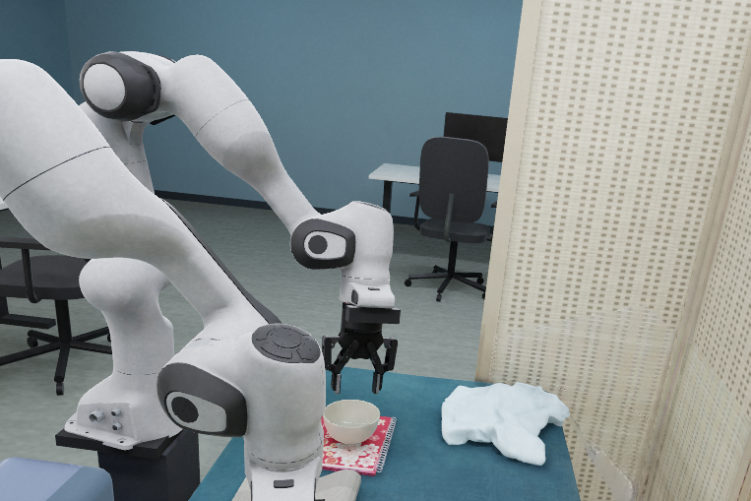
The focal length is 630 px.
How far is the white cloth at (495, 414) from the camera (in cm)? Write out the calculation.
Actual size ≈ 23.4 cm
Edge pixels: (443, 403), (544, 426)
Apparent size = √((544 − 443)² + (426 − 403)²) = 104 px
Depth = focal length × actual size ÷ apparent size = 630 × 23.4 ÷ 104 = 141.8 cm
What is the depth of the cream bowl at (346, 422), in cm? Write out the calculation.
Actual size ≈ 11.0 cm
Edge pixels: (323, 422), (378, 422)
Apparent size = 378 − 323 = 55 px
Depth = focal length × actual size ÷ apparent size = 630 × 11.0 ÷ 55 = 126.0 cm
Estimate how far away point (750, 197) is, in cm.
131.7
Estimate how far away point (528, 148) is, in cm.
146.6
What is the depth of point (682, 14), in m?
1.362
